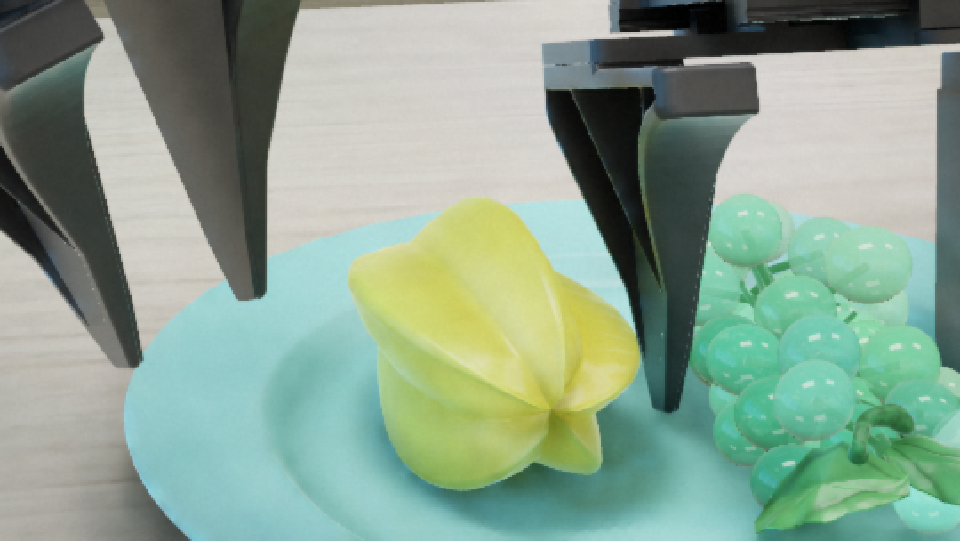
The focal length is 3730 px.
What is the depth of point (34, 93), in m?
0.675
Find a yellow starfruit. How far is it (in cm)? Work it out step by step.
Pixel: (477, 372)
Edge pixels: (377, 375), (620, 311)
Span in the image = √((620 - 377)² + (375 - 311)²) = 251 px
Physical span ≈ 5.7 cm
Distance = focal length × physical span / span in the image = 3730 × 5.7 / 251 = 84.7 cm
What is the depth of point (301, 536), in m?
0.780
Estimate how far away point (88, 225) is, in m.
0.719
